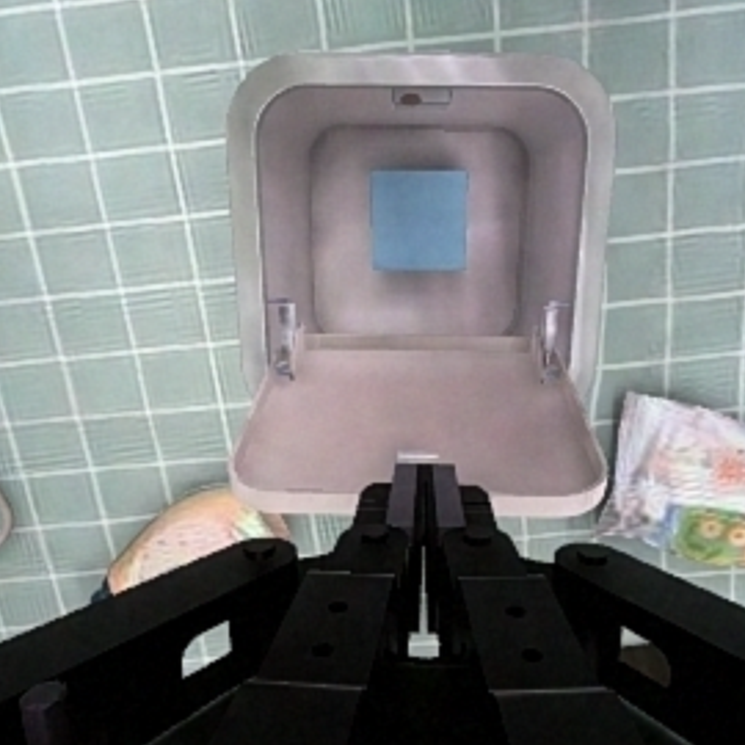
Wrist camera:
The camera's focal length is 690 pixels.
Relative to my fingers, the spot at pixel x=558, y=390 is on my right.
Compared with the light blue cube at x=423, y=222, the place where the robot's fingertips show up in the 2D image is lower.
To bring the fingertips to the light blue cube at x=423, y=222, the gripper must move 0.0 cm left, 6.3 cm up and 23.8 cm forward.
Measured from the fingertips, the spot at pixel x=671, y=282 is 33.4 cm away.
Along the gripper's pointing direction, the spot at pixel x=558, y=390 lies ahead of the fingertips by 12.3 cm.
